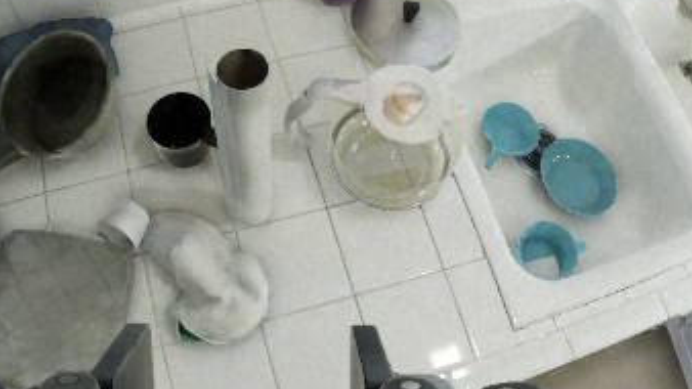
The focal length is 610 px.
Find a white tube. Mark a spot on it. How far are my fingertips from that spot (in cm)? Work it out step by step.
Where the fingertips would meet: at (251, 355), depth ≈ 16.2 cm
White tube: at (236, 76), depth ≈ 51.1 cm
Ahead = object depth − fingertip depth = 51.1 − 16.2 = 34.9 cm
Right of the fingertips ≈ -3.5 cm
Down from the fingertips ≈ -14.6 cm
Total distance = √(ahead² + right² + down²) = √(34.9² + (-3.5)² + (-14.6)²) = 38.0 cm
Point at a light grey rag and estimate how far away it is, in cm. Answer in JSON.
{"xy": [197, 263], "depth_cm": 65.2}
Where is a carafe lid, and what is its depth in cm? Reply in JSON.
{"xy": [412, 91], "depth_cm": 62.5}
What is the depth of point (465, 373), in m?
0.65
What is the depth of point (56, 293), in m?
0.66
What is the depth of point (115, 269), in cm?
68.0
